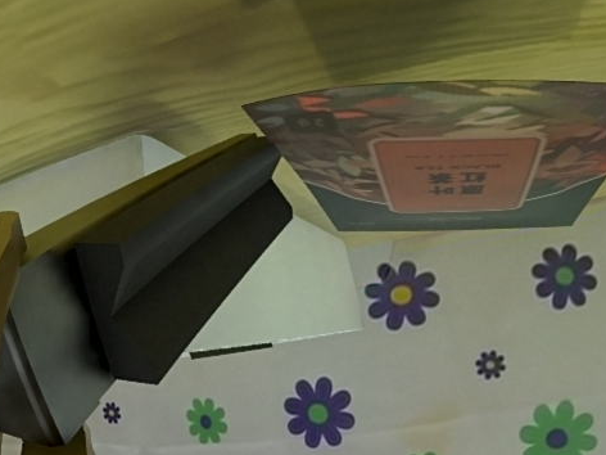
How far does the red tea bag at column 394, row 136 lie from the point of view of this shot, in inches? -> 4.2 in
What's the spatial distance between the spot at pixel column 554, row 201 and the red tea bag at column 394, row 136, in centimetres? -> 6.0 cm
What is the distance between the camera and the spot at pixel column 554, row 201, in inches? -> 5.4 in
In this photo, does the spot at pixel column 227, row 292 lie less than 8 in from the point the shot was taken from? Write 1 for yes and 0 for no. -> 1
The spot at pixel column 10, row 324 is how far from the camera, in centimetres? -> 5.3 cm
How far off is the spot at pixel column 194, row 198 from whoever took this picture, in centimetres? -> 8.0 cm
